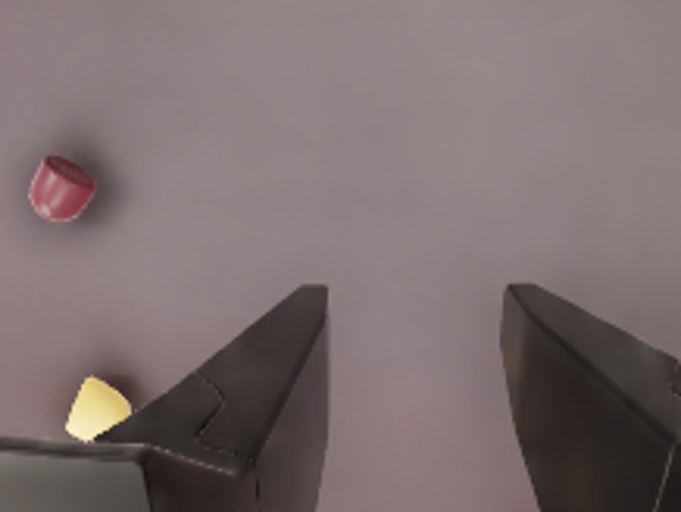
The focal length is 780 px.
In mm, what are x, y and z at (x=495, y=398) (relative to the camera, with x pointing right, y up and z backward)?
(34, -32, -168)

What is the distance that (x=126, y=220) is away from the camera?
164 mm

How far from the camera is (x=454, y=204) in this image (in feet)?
0.532

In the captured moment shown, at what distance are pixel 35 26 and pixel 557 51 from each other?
114 mm

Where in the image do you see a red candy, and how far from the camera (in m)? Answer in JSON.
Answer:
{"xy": [70, 188], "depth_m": 0.151}

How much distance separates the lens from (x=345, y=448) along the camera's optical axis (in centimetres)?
17.0

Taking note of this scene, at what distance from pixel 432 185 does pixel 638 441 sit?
0.101 m

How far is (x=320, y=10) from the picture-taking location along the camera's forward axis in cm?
15.7

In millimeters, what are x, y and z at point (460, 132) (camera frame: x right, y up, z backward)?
(25, 26, -160)

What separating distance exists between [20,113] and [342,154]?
0.072m

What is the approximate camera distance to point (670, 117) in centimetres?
15.9

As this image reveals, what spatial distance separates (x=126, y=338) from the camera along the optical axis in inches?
6.58

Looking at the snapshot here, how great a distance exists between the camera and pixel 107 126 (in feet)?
0.528

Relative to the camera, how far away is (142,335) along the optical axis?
0.167 metres
